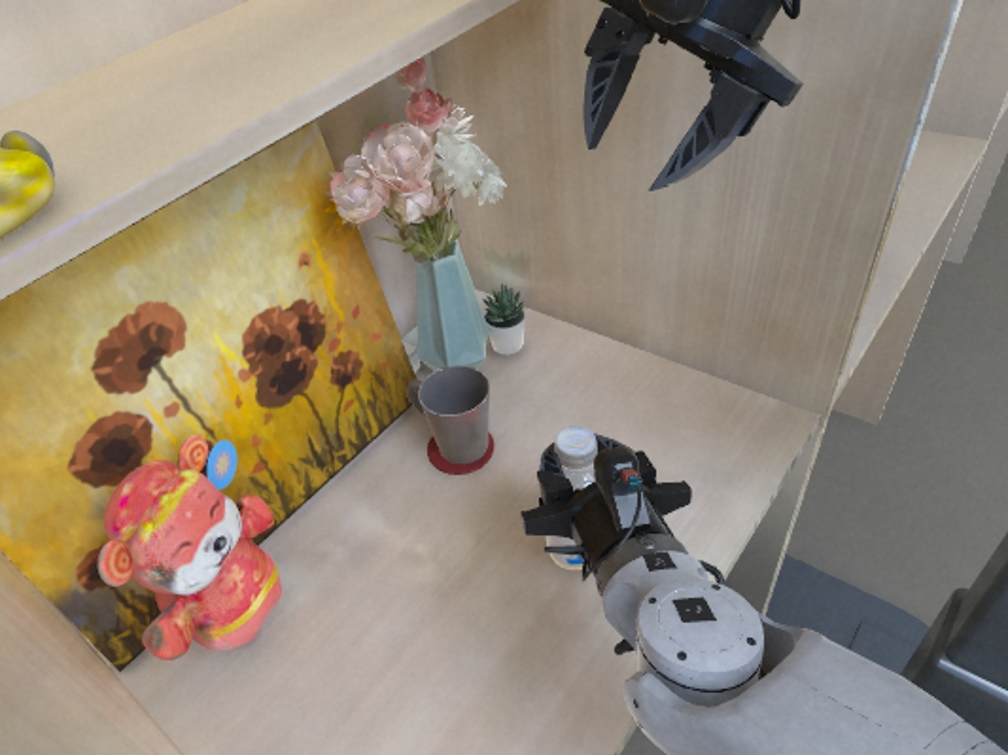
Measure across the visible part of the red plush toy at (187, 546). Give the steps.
Physical span ≈ 21.5 cm
Opposite edges: (141, 465), (242, 643)
Apparent span = √((242 − 141)² + (643 − 465)²) = 205 px
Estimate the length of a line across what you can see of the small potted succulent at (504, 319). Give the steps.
Physical span ≈ 10.4 cm
Opposite edges: (501, 283), (508, 353)
Apparent span = √((508 − 501)² + (353 − 283)²) = 70 px
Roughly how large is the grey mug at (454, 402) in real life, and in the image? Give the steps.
Physical span ≈ 12.5 cm
Opposite edges: (438, 369), (482, 456)
Apparent span = √((482 − 438)² + (456 − 369)²) = 97 px
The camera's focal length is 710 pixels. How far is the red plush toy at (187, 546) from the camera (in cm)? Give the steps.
Depth = focal length × physical span / apparent span = 710 × 21.5 / 205 = 74.5 cm
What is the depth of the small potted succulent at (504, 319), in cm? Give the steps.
Depth = focal length × physical span / apparent span = 710 × 10.4 / 70 = 105.5 cm
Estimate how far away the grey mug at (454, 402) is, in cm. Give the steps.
Depth = focal length × physical span / apparent span = 710 × 12.5 / 97 = 91.5 cm
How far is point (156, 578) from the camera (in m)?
0.67
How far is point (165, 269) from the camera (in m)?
0.71
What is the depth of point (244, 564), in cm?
74.8
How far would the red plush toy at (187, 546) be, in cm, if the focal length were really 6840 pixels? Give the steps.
Depth = focal length × physical span / apparent span = 6840 × 21.5 / 205 = 717.4 cm
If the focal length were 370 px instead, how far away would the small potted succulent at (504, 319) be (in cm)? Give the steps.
Depth = focal length × physical span / apparent span = 370 × 10.4 / 70 = 55.0 cm
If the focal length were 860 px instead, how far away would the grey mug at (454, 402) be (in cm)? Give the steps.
Depth = focal length × physical span / apparent span = 860 × 12.5 / 97 = 110.8 cm
